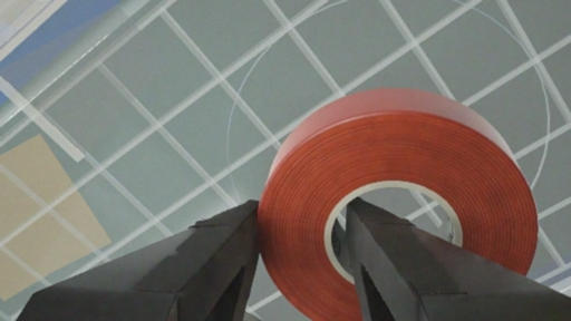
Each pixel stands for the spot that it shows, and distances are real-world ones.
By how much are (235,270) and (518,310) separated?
2.59 inches

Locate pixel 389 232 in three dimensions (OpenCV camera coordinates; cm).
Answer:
(2.3, 1.6, 12.4)

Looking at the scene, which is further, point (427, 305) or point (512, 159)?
point (512, 159)

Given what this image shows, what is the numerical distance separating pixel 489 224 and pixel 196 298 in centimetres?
7.9

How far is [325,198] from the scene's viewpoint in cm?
14.4

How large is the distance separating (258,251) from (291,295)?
1.6 centimetres

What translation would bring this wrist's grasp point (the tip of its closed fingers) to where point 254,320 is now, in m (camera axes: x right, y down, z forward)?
(-0.016, 0.043, 0.029)

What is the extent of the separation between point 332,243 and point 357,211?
0.014m

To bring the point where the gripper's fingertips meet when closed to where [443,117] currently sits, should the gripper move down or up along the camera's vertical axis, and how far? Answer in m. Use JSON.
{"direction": "up", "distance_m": 0.022}

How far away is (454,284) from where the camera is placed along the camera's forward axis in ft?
0.302

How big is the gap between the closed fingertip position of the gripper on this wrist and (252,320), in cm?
5.4

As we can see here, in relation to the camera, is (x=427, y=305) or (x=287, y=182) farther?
(x=287, y=182)

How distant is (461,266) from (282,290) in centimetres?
6.8

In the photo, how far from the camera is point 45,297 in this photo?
3.52 inches

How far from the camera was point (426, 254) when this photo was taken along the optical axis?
0.354ft

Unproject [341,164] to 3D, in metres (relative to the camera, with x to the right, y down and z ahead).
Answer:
(0.014, 0.001, 0.139)

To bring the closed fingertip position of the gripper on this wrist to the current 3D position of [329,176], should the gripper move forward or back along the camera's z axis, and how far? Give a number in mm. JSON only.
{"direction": "back", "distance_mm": 22}

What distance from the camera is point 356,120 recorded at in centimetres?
13.3

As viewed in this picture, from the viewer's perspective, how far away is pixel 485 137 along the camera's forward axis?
131 mm

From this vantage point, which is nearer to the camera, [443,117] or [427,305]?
[427,305]

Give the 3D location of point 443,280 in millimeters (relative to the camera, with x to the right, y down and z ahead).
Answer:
(27, 20, 94)

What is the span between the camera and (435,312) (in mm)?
84

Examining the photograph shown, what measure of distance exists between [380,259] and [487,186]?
0.040m

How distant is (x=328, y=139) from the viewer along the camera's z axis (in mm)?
136

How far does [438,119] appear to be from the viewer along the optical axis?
130 mm
